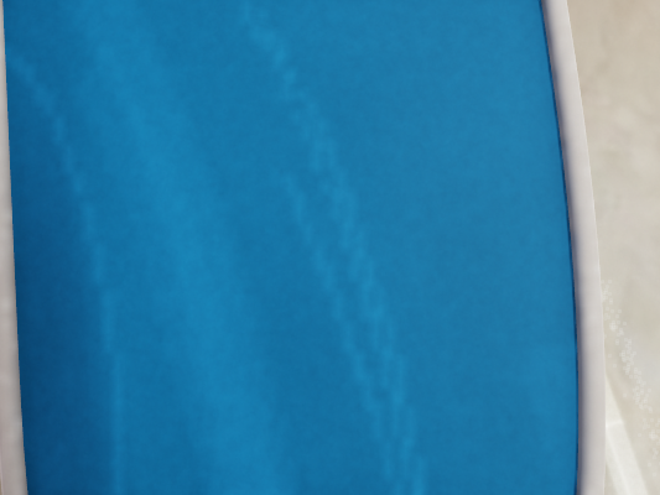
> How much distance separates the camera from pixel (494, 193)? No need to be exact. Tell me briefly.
Roughly 7 cm.
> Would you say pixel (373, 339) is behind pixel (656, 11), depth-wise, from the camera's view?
no
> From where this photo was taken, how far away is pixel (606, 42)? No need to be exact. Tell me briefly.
14 cm.
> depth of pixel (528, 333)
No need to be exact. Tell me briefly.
About 7 cm.
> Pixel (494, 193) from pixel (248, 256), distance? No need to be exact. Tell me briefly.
About 4 cm, straight-line.
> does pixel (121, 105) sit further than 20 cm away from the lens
no
